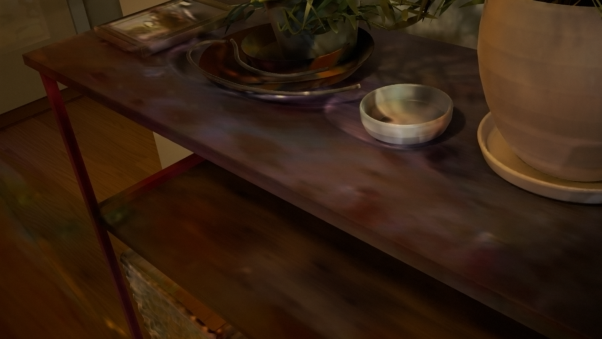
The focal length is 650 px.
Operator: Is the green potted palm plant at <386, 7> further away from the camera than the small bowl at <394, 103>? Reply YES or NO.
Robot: NO
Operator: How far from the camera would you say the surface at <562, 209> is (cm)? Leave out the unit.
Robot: 51.7
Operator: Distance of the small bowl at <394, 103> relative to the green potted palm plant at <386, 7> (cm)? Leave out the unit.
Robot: 13.0
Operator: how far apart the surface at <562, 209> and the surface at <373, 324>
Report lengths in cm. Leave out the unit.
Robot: 38.7
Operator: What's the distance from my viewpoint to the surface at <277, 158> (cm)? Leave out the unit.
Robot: 63.1
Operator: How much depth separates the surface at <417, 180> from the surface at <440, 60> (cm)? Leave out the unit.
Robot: 21.0
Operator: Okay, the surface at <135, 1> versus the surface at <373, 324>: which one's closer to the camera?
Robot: surface at <373, 324>
